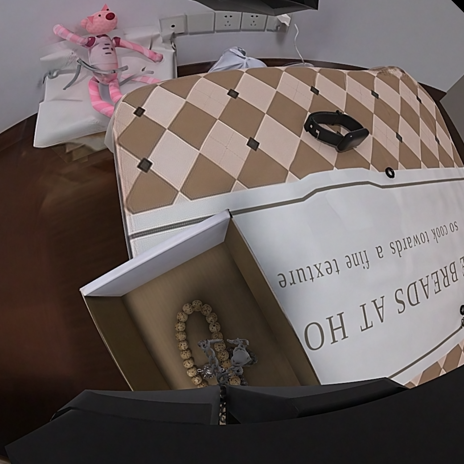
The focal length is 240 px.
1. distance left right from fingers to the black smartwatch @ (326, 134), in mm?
Right by 129 mm.
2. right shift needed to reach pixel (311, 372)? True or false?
True.
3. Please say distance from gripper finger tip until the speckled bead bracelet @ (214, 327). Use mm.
118 mm.
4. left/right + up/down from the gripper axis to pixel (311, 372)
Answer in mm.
Right by 68 mm; down by 16 mm.
